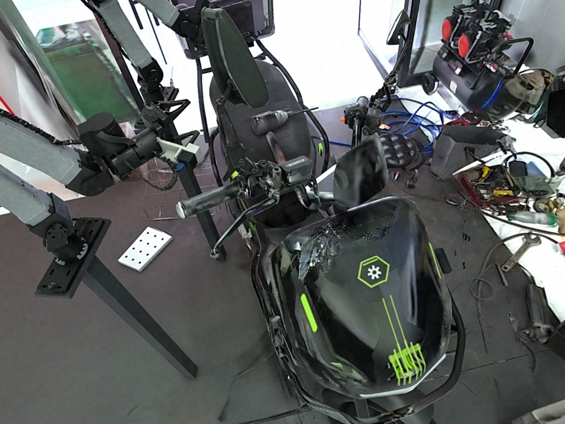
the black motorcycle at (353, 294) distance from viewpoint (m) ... 0.77
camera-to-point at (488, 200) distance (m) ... 1.88
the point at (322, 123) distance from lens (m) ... 2.54
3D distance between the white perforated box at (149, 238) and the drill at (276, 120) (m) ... 1.15
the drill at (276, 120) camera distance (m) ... 1.24
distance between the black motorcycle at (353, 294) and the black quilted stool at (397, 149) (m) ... 1.46
